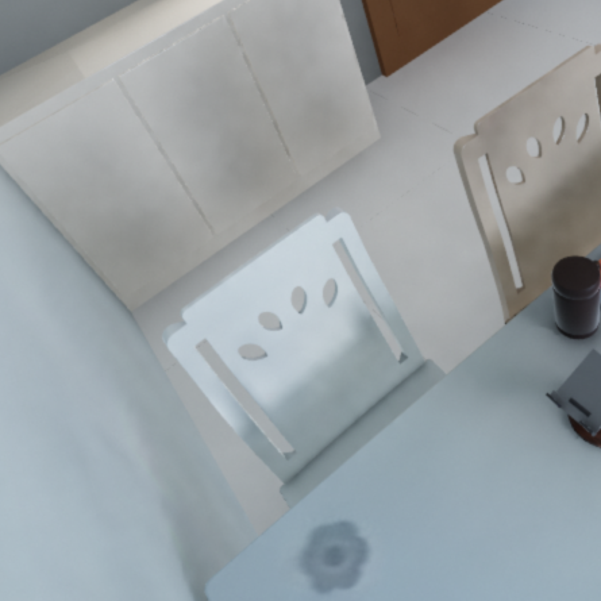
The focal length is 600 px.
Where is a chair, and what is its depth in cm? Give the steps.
Pixel: (357, 378)
Edge pixels: (223, 418), (388, 292)
Size in the image = sqrt((388 - 223)**2 + (418 - 292)**2) = 208 px
True size ~ 37.6 cm
Depth = focal length * true size / size in the image = 600 * 37.6 / 208 = 108.5 cm
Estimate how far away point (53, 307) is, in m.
1.216
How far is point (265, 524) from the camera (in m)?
1.622
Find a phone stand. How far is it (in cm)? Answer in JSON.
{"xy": [596, 382], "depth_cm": 79.0}
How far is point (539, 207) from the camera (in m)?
1.221
